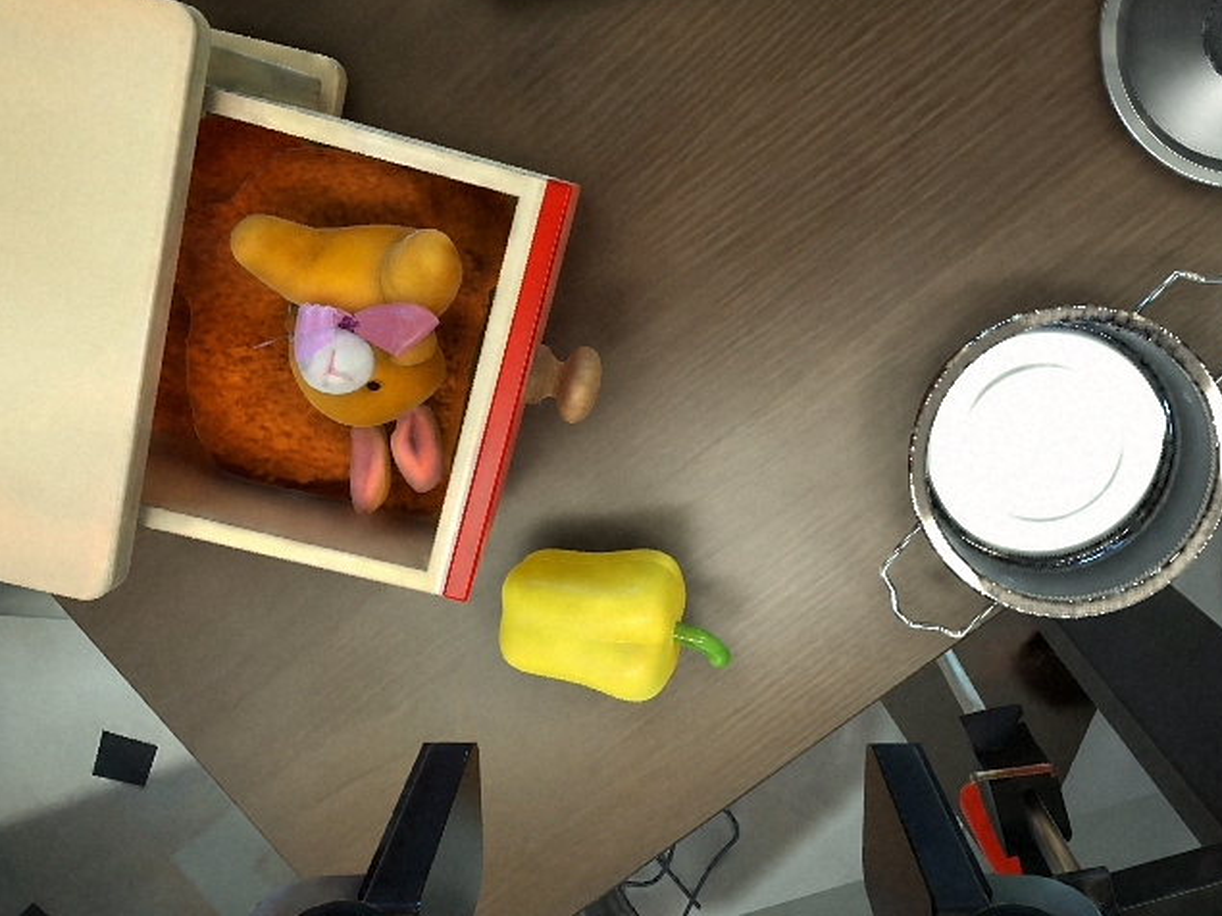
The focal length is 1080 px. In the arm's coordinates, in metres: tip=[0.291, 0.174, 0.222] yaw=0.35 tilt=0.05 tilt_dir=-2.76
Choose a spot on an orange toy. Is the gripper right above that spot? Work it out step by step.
Orange toy: pixel (393, 272)
Where the gripper would land: (697, 455)
Error right in the image ≈ -0.074 m
Error up in the image ≈ 0.069 m
Image right, in the arm's axes = (cos(yaw), sin(yaw)) = (cos(0.35), sin(0.35)) = (0.939, 0.343)
Image up, in the arm's axes = (-sin(yaw), cos(yaw)) = (-0.343, 0.939)
Move = error right × image right + error up × image up = -0.074 × (0.939, 0.343) + 0.069 × (-0.343, 0.939) = (-0.093, 0.039) m
Target = tip + move = (0.291, 0.174) + (-0.093, 0.039) = (0.198, 0.213) m
Length of the move = √((-0.093)² + 0.039²) = 0.101 m
Lined up (within 0.02 m)? 0.101 ≥ 0.02, so no
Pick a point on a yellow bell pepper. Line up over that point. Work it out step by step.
Yellow bell pepper: pixel (585, 614)
Where the gripper would land: (697, 455)
Error right in the image ≈ -0.033 m
Error up in the image ≈ -0.042 m
Image right, in the arm's axes = (cos(yaw), sin(yaw)) = (cos(0.35), sin(0.35)) = (0.939, 0.343)
Image up, in the arm's axes = (-sin(yaw), cos(yaw)) = (-0.343, 0.939)
Move = error right × image right + error up × image up = -0.033 × (0.939, 0.343) + (-0.042) × (-0.343, 0.939) = (-0.017, -0.051) m
Target = tip + move = (0.291, 0.174) + (-0.017, -0.051) = (0.274, 0.123) m
Length of the move = √((-0.017)² + (-0.051)²) = 0.054 m
Lined up already (within 0.02 m)? 0.054 ≥ 0.02, so no
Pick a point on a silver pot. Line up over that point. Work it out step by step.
Silver pot: pixel (1026, 478)
Where the gripper would land: (697, 455)
Error right in the image ≈ 0.111 m
Error up in the image ≈ -0.007 m
Image right, in the arm's axes = (cos(yaw), sin(yaw)) = (cos(0.35), sin(0.35)) = (0.939, 0.343)
Image up, in the arm's axes = (-sin(yaw), cos(yaw)) = (-0.343, 0.939)
Move = error right × image right + error up × image up = 0.111 × (0.939, 0.343) + (-0.007) × (-0.343, 0.939) = (0.107, 0.032) m
Target = tip + move = (0.291, 0.174) + (0.107, 0.032) = (0.398, 0.206) m
Length of the move = √(0.107² + 0.032²) = 0.112 m
Lined up already (within 0.02 m)? 0.112 ≥ 0.02, so no
